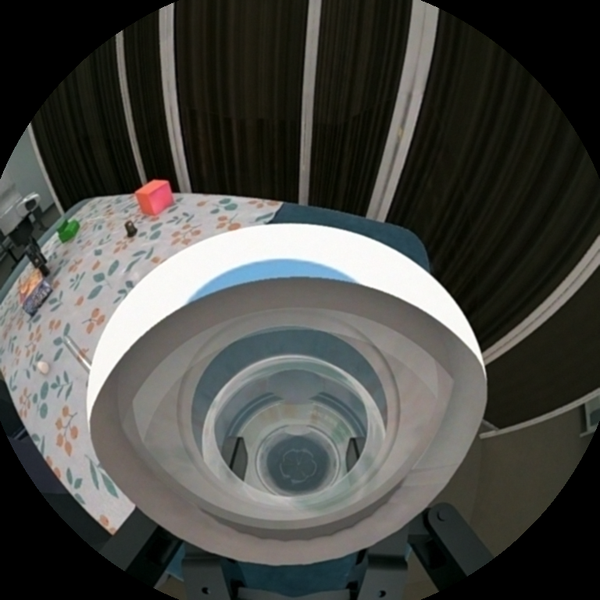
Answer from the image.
The green toy brick at (x=73, y=226): less than 190 millimetres from camera?
no

Given the glass tube at (x=83, y=359) and the orange red cube at (x=158, y=193), return the one farther from the camera.
Farther: the orange red cube

Of the spot at pixel (x=187, y=519) and the spot at pixel (x=99, y=205), which lies nearer to the camera?
That's the spot at pixel (x=187, y=519).

I'd like the distance from the camera to the spot at pixel (x=246, y=166). [millimeters]
753 millimetres from the camera.

What depth would a depth sensor at the camera report for the spot at pixel (x=512, y=257)? [millimeters]
Looks like 338 millimetres.

need distance the green toy brick at (x=73, y=226) to the spot at pixel (x=246, y=166)
[millimeters]
I'd say 681 millimetres.

How much distance separates the camera from the spot at pixel (x=430, y=244)? [millimeters]
The spot at pixel (x=430, y=244) sits about 494 millimetres away.

